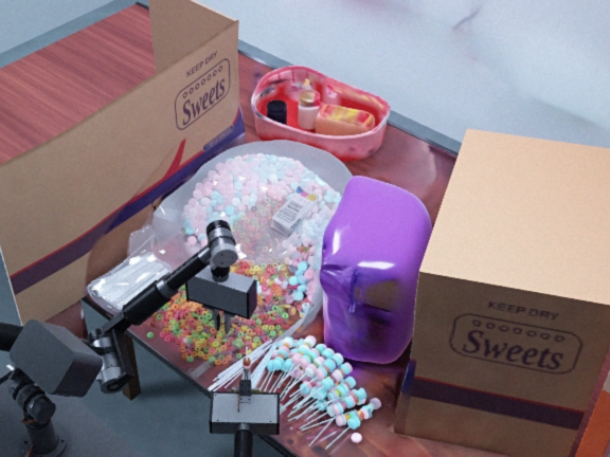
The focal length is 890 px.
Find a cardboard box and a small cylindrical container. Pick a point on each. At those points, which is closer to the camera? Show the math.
Cardboard box: pixel (536, 232), depth ≈ 179.4 cm
Small cylindrical container: pixel (305, 122), depth ≈ 293.4 cm
Depths: 179.4 < 293.4
Closer: cardboard box
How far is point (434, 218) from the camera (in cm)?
261.7
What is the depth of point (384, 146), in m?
2.883
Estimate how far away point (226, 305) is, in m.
1.935
